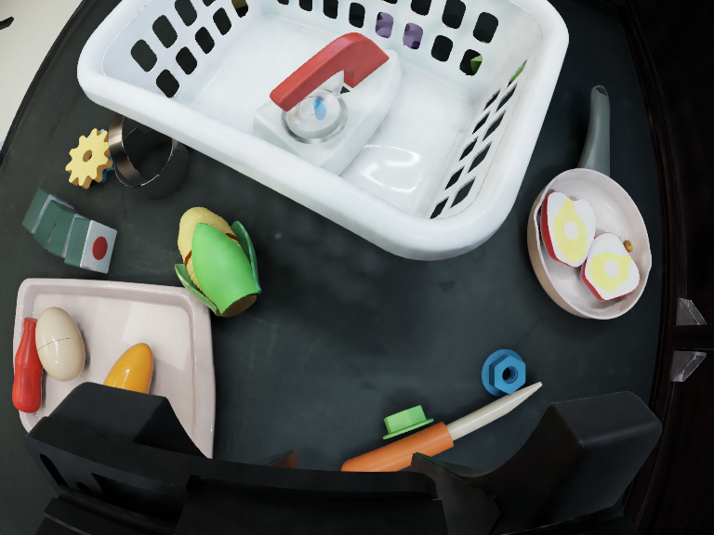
point-to-point distance the egg located at <62, 369>–the green leafy toy located at <227, 281> = 0.158 metres
the spot at pixel <713, 170> to the spot at pixel <621, 165> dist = 0.100 metres
Euclidean distance the white plastic basket located at <395, 170> to the spot at pixel <389, 380> = 0.150 metres
d(the spot at pixel <403, 174>, the spot at pixel <157, 300>) = 0.205 metres
3D distance between the spot at pixel <224, 356> and the spot at pixel <699, 244> = 0.425 metres
sensor-to-white plastic basket located at <395, 170> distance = 0.256 metres
sensor-to-egg located at <62, 369> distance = 0.198 metres
depth of the green leafy toy located at <227, 281> = 0.205 metres
